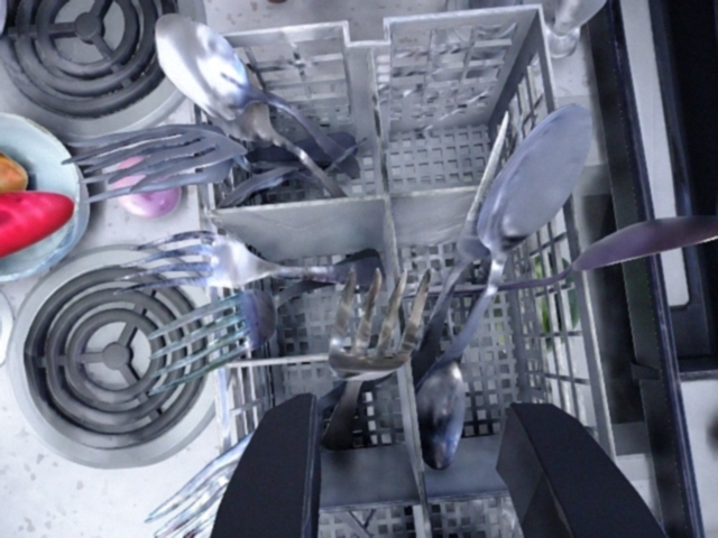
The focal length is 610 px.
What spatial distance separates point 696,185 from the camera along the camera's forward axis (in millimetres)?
345

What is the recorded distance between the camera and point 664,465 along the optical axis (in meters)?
0.315

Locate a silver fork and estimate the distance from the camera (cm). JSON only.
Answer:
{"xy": [359, 369], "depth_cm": 22.5}

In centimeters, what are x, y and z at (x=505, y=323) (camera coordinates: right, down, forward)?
(8.2, 3.0, 33.9)

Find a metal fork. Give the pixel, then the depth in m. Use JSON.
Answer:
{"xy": [229, 146], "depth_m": 0.211}

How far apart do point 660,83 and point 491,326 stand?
6.88 inches

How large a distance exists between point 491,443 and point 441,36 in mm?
211

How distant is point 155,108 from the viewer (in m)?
0.344

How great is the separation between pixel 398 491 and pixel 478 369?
0.184 metres

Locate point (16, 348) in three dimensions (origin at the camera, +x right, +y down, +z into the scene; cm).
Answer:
(-18.5, 4.3, 32.8)

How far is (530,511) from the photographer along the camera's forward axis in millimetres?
129

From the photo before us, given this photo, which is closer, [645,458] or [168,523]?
[168,523]

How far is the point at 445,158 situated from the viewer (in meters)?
0.347

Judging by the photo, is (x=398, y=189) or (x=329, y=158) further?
(x=398, y=189)

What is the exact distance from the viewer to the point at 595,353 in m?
0.223

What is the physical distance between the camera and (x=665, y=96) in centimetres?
35.5

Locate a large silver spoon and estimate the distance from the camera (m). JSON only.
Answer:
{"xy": [204, 83], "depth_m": 0.228}

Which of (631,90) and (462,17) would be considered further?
(631,90)

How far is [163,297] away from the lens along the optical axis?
337 mm

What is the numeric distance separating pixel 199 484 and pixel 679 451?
222 millimetres
